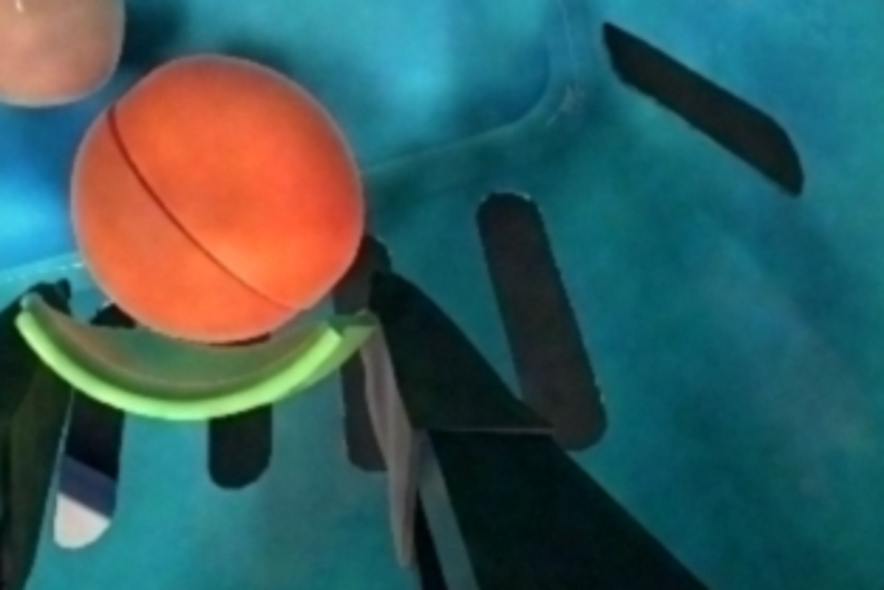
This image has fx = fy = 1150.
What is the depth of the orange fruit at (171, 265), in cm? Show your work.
True size ≈ 4.8 cm
Endpoints: (76, 156), (235, 339)
Size in the image = √((235 − 76)² + (339 − 156)²) = 242 px
Distance = focal length × true size / size in the image = 1150 × 4.8 / 242 = 22.8 cm
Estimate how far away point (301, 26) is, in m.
0.258
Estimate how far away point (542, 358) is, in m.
0.294
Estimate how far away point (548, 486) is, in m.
0.097
